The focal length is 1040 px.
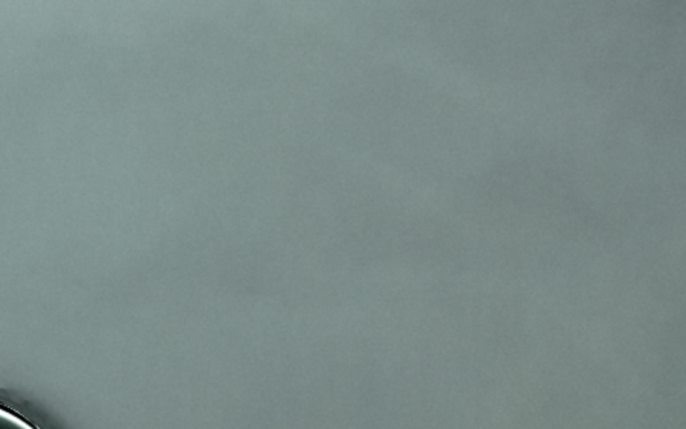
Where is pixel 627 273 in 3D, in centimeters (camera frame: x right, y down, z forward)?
(2.4, 0.5, 8.9)

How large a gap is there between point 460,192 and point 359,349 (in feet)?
0.05

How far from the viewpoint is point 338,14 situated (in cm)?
8.6

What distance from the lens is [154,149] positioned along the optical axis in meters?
0.09

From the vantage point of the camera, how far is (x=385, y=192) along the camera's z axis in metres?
0.09

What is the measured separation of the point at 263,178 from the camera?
0.285ft

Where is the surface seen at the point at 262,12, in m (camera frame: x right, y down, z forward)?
(-0.007, -0.017, 0.086)

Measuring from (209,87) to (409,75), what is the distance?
1.7 cm

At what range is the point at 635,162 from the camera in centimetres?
8.8

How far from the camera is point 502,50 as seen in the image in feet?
0.29

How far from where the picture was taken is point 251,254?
0.09 metres

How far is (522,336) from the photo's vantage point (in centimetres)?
8.9

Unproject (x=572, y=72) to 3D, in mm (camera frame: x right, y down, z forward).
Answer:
(19, -12, 88)

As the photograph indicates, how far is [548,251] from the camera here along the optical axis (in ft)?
0.29
